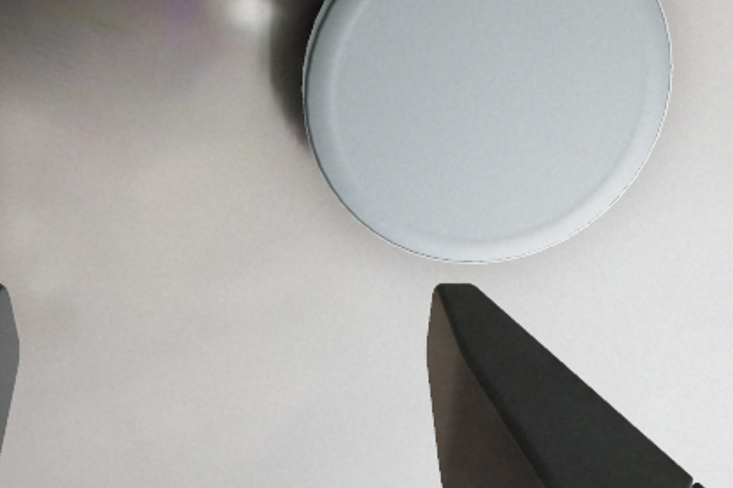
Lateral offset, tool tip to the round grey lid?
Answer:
Right by 3.3 centimeters.
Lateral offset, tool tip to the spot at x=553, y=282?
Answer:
Right by 6.2 centimeters.
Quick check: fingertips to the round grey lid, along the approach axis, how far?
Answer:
6.4 centimeters.
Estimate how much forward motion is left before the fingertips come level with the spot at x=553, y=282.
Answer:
6.7 centimeters.
